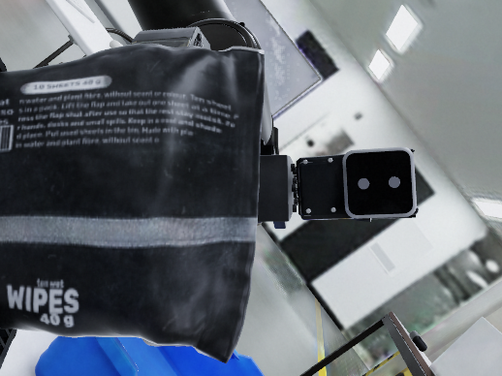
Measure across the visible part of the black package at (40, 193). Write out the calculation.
True span ≈ 6.9 cm
Edge pixels: (38, 331), (42, 66)
Apparent span = sqrt((42 - 38)^2 + (331 - 66)^2) = 265 px
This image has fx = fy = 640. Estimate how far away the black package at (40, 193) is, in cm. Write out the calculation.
Distance = focal length * true span / apparent span = 640 * 6.9 / 265 = 16.7 cm
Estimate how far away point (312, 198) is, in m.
0.40
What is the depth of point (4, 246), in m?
0.16
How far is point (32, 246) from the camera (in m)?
0.16
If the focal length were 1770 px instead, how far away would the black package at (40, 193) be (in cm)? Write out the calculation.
Distance = focal length * true span / apparent span = 1770 * 6.9 / 265 = 46.1 cm
